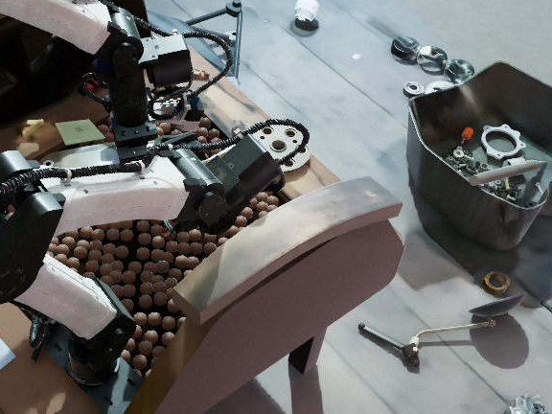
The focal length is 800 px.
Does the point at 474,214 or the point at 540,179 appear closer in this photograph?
the point at 474,214

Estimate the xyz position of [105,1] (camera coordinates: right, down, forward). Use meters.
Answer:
(-0.238, -0.287, 1.112)

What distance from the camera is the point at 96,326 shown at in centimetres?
97.0

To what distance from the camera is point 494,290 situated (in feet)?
5.874

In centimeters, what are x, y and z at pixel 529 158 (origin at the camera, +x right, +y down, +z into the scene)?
(64.5, -12.3, 207.6)

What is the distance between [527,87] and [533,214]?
1.412ft

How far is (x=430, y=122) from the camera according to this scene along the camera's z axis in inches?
79.41

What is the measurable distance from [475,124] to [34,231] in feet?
5.243

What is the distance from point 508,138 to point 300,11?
687mm

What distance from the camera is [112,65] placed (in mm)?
1126

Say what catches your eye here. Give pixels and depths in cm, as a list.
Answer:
- black parts tub (545, 117): 206.1 cm

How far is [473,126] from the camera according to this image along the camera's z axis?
2.129m

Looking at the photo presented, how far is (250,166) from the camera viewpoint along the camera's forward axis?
97.6cm

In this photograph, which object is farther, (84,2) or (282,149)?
(282,149)

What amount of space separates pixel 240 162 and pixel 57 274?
0.849ft

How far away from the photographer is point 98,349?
3.301 ft

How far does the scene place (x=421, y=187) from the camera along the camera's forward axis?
6.372 ft

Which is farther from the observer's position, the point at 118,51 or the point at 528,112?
the point at 528,112
